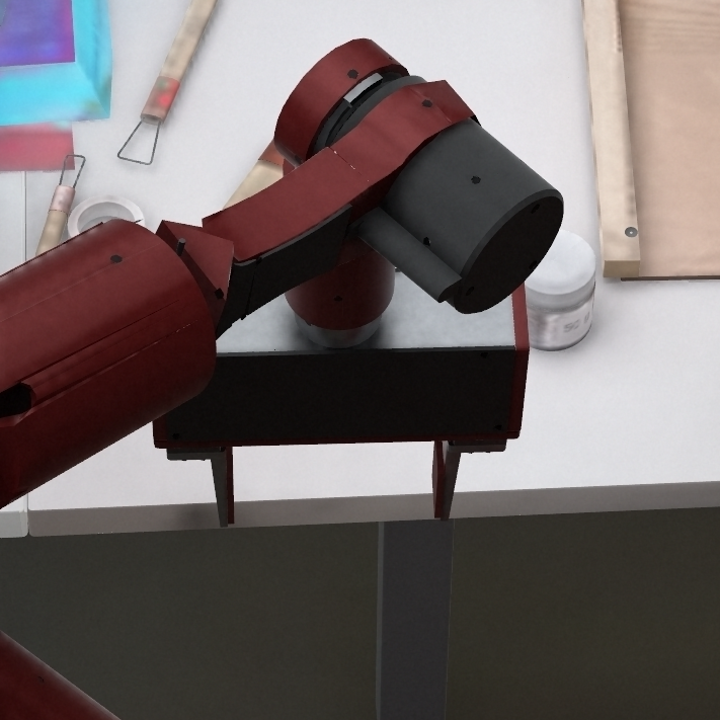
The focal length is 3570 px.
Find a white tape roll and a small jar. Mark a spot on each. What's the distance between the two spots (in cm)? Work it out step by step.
White tape roll: at (76, 218), depth ≈ 208.6 cm
Small jar: at (578, 318), depth ≈ 204.0 cm
Difference in the image plane ≈ 29.9 cm
Depth difference = 208.6 − 204.0 = 4.6 cm
Total distance = √(difference in the image plane² + depth difference²) = √(29.9² + 4.6²) = 30.3 cm
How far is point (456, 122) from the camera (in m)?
1.352
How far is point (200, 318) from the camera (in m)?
1.260
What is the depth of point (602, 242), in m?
2.090
